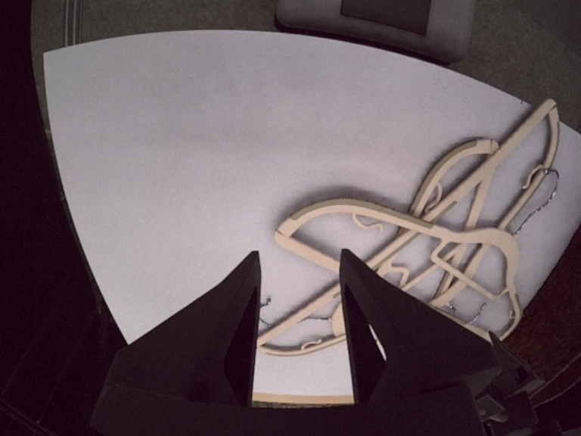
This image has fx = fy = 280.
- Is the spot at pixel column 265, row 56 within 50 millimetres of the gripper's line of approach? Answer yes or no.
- No.
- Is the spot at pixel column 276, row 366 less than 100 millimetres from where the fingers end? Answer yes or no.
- No.
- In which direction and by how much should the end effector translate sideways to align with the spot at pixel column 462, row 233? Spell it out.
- One hundred fifty-one millimetres to the right.
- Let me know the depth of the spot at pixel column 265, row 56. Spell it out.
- One hundred sixty-three millimetres.
